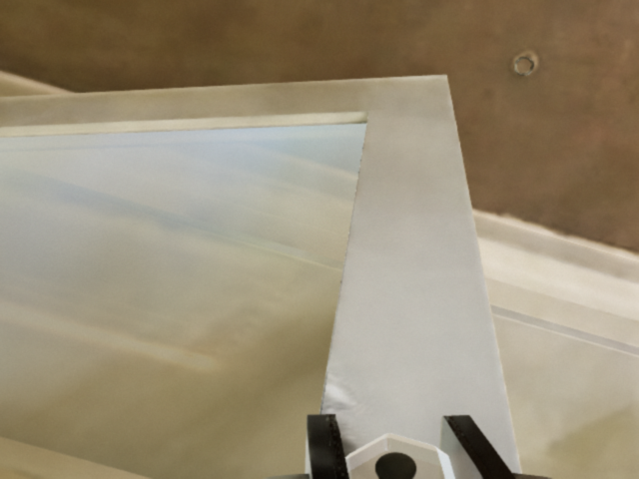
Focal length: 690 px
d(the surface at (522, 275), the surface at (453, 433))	512 mm
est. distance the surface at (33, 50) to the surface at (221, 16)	187 mm
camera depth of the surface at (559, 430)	672 mm
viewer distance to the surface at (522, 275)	640 mm
